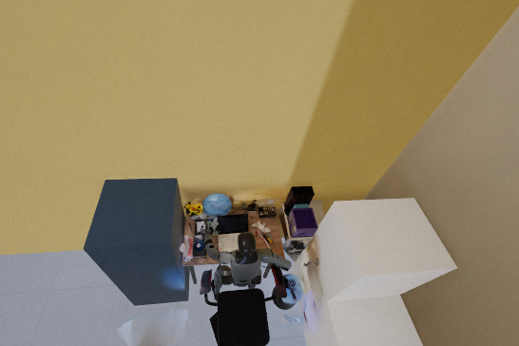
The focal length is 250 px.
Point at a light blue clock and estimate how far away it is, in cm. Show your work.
Position in the image: (222, 208)
Edge pixels: (202, 205), (231, 205)
Size in pixels = 231 − 202 = 29 px
Real size ≈ 25.1 cm
Distance = focal length × real size / size in pixels = 250 × 25.1 / 29 = 216.4 cm
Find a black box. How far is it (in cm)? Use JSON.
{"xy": [293, 198], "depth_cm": 203.0}
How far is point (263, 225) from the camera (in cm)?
215.7
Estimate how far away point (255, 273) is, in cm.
171.7
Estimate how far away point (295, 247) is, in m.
2.261
